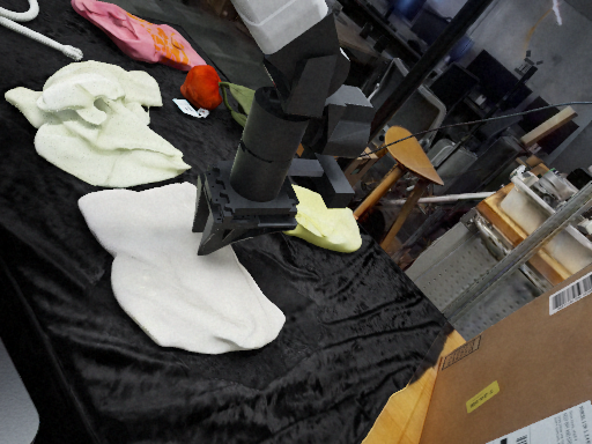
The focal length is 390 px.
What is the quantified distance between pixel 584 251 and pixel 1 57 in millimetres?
1404

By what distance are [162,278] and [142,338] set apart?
6.5 centimetres

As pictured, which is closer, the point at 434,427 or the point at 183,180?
the point at 434,427

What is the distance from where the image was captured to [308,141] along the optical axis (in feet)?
1.285

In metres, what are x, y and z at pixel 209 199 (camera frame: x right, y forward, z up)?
(-0.092, 0.412, 0.024)

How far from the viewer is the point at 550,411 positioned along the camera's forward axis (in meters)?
0.366

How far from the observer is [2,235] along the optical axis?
38.6 cm

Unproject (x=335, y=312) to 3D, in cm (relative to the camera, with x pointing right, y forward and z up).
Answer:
(6.1, 58.8, -13.8)

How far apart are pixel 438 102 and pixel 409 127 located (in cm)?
17.9

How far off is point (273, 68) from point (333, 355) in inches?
14.09

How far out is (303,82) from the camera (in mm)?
303

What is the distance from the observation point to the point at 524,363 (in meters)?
0.458

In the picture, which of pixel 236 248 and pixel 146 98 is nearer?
pixel 236 248

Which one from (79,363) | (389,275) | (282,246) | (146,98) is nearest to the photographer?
(79,363)

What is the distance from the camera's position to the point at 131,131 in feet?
1.855

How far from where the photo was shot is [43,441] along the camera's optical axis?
1.291ft

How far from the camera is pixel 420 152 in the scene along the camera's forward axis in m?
1.845
